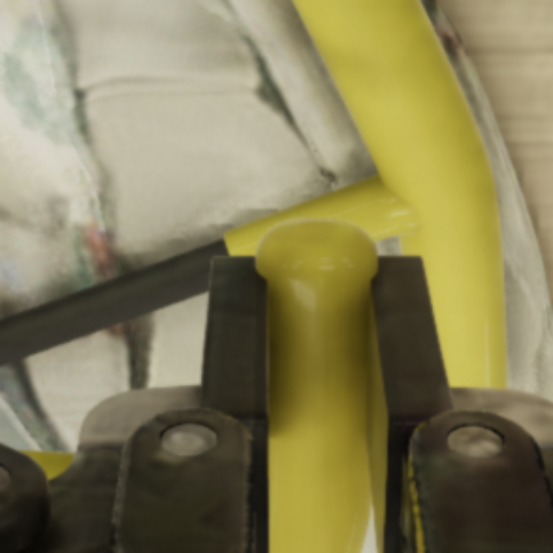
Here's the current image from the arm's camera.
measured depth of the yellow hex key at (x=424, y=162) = 24.7 centimetres
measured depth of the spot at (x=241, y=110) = 24.4 centimetres
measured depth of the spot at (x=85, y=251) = 26.7 centimetres
